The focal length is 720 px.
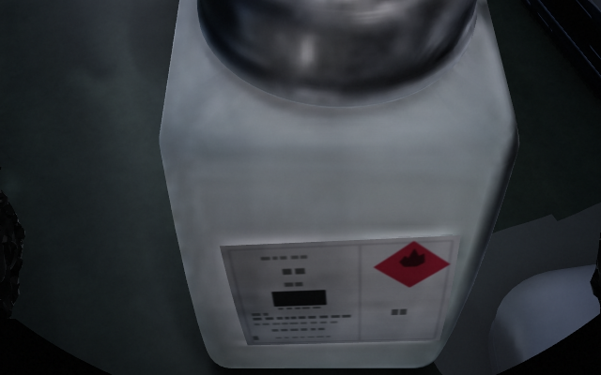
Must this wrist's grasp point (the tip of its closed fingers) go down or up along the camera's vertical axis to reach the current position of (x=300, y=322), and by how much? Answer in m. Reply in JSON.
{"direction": "down", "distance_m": 0.021}

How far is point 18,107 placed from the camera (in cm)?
21.3

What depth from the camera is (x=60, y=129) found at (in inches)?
8.17

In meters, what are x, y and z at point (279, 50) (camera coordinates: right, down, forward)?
(-0.003, -0.018, 0.093)

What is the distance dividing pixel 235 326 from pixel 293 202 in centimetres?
3.9

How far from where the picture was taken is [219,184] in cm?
10.5

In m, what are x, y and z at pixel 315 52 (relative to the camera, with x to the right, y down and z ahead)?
(0.002, -0.017, 0.092)

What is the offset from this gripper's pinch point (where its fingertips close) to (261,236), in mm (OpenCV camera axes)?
(-7, 4, 0)

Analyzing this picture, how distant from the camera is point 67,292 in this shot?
0.578ft

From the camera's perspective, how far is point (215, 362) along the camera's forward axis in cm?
16.0

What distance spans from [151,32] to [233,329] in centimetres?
12.8

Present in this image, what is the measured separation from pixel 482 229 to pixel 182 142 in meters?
0.048

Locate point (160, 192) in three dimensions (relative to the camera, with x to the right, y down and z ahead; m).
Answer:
(-0.038, 0.001, 0.194)

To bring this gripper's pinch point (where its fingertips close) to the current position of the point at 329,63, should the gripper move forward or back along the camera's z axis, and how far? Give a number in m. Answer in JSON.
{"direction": "back", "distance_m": 0.020}

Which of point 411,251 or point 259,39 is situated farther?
point 411,251

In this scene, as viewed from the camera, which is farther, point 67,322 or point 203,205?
point 67,322

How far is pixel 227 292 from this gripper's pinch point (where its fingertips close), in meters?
0.023

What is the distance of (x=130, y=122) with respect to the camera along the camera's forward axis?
21.0cm

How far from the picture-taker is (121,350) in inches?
6.58

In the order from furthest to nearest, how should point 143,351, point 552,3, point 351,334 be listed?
point 552,3
point 143,351
point 351,334

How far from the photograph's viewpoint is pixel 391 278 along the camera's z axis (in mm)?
122

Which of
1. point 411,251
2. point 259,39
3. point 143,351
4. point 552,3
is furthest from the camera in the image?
point 552,3

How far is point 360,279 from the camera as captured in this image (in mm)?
122

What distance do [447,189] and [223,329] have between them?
55 mm

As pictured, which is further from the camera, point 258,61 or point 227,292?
point 227,292

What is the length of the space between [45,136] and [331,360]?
108 mm
